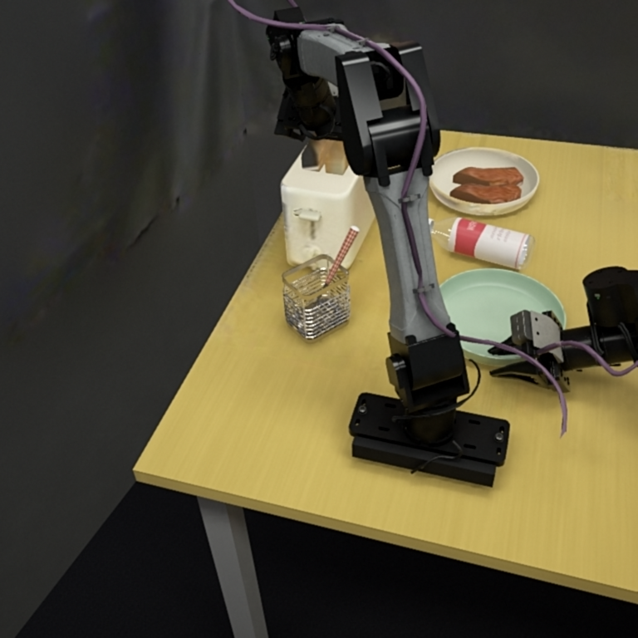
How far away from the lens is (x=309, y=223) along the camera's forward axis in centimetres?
118.6

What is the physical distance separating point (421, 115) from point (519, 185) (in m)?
0.717

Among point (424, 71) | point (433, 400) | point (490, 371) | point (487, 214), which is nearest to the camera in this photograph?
point (424, 71)

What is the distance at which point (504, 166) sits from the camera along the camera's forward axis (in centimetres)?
146.3

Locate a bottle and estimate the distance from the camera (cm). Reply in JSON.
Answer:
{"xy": [496, 251], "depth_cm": 121.6}

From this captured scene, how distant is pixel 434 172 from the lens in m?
1.441

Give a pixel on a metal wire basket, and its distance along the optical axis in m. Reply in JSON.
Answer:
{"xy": [330, 323], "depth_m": 1.121}

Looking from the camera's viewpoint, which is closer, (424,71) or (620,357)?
(424,71)

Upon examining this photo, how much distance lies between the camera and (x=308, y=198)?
3.783ft

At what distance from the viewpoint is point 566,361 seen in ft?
3.217

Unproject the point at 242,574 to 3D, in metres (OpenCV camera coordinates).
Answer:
(-0.125, 0.421, 1.203)

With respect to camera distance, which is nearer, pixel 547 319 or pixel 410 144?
pixel 410 144

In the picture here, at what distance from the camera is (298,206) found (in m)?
1.170

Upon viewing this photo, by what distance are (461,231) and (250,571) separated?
2.234ft

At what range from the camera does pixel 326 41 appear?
861 millimetres

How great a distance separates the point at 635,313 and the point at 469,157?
65.6cm

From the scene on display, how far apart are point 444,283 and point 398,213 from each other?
39.2 centimetres

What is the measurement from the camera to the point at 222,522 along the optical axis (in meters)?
1.097

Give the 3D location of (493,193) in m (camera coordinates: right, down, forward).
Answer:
(0.324, -0.233, 1.361)
